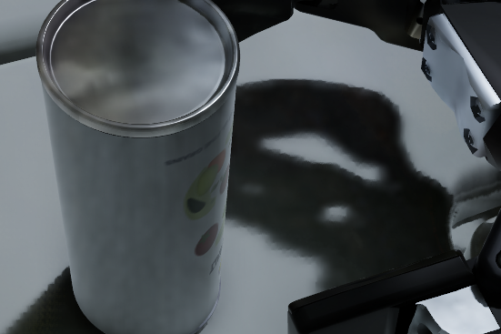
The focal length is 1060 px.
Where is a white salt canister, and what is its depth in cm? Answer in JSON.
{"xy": [144, 142], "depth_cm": 20.5}
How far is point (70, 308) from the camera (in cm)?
28.8
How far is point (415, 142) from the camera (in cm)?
32.4
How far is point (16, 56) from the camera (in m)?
0.343
